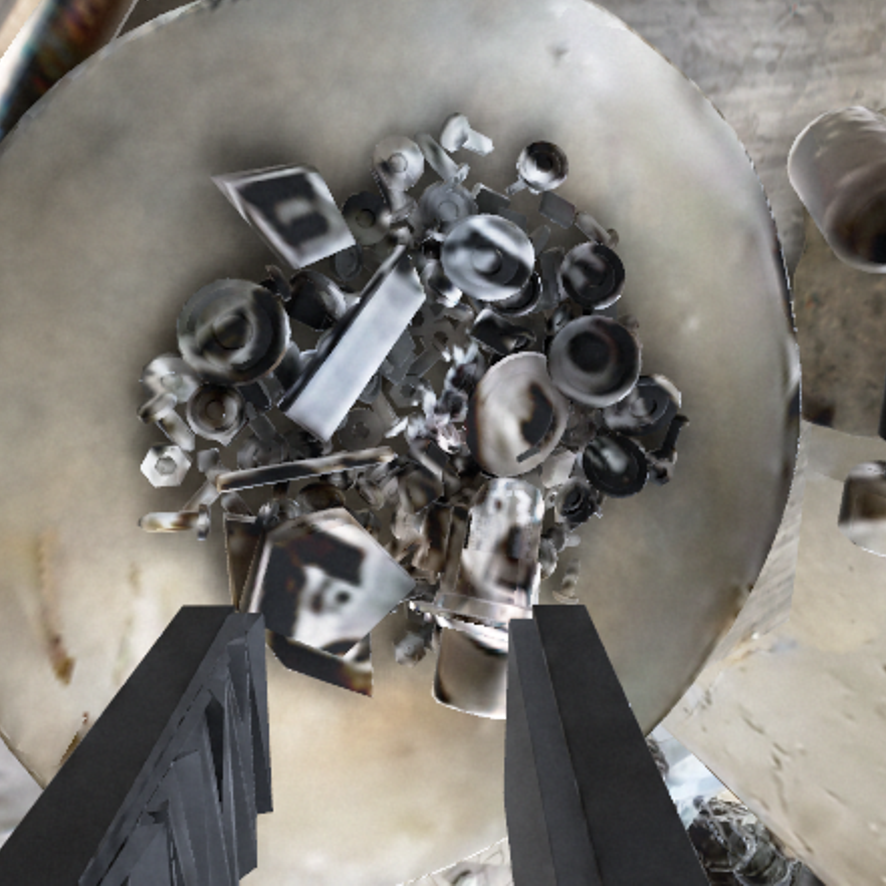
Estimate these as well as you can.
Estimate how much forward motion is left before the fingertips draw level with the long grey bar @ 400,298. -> ~2.5 inches
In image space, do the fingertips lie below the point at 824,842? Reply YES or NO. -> NO
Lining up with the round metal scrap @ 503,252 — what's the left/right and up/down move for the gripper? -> 0.8 inches to the right, 2.1 inches up
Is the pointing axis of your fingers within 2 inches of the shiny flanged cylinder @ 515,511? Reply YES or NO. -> YES
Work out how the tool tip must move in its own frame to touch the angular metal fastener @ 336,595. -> 0.6 inches to the left, 0.6 inches down, 2.1 inches forward
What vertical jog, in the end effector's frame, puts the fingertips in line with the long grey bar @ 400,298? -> 1.8 inches up
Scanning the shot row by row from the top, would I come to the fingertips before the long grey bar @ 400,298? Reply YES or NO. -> NO
